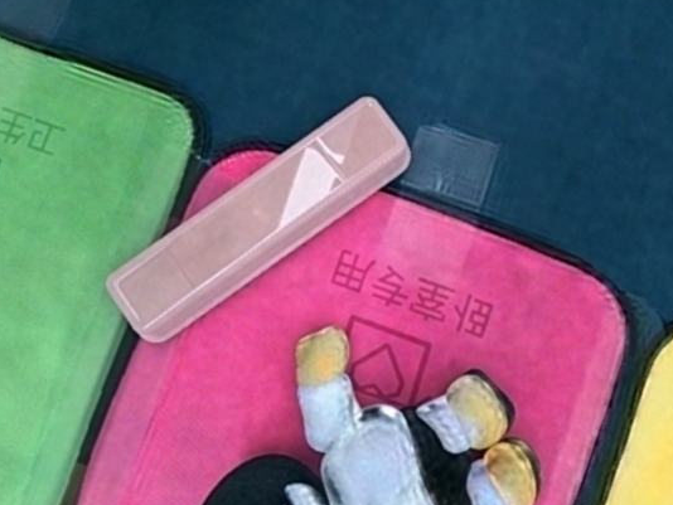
hey which is further back, the point at 403,447 or the point at 640,92 The point at 640,92.
Could you estimate how far the point at 576,423 is from the camera (m)? 0.248 metres.
What's the z-distance of the pink case at 230,246 from the camera (m)? 0.231 metres.
How far are the pink case at 230,246 and the point at 640,92 from each other (m)? 0.283 metres.
What's the difference between how far the point at 185,0 is and how far the point at 328,427 is from the camera (m)? 0.080 metres.
